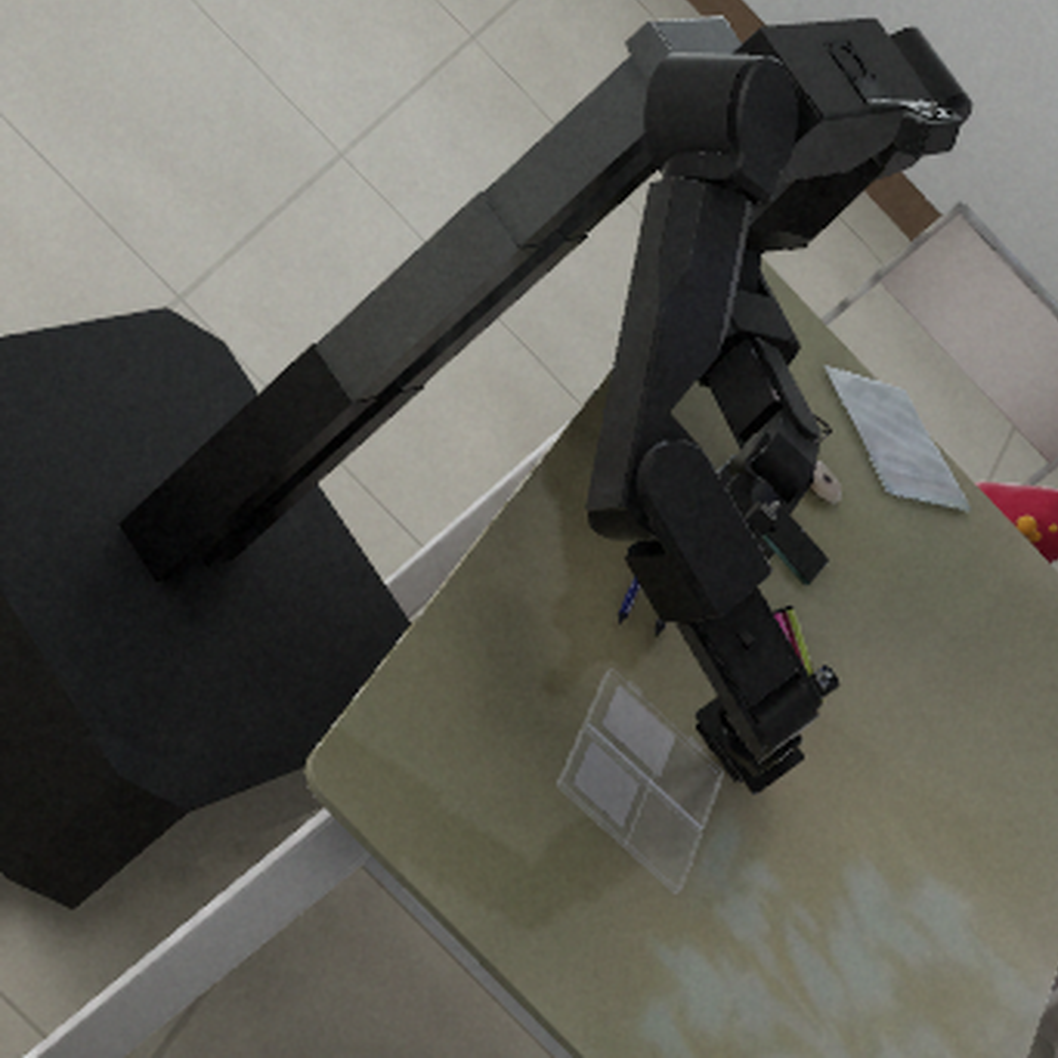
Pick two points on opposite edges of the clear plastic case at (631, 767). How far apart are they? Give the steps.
Actual size: about 16.3 cm
Edges: (583, 723), (702, 832)
Apparent size = sqrt((702 - 583)^2 + (832 - 723)^2) = 161 px
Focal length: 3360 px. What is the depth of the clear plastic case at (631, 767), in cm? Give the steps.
Depth = focal length * actual size / apparent size = 3360 * 16.3 / 161 = 340.2 cm
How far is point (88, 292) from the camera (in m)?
4.441
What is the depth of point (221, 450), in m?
3.705
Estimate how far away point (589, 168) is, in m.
3.439
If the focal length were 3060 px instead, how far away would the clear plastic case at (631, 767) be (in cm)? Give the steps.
Depth = focal length * actual size / apparent size = 3060 * 16.3 / 161 = 309.8 cm
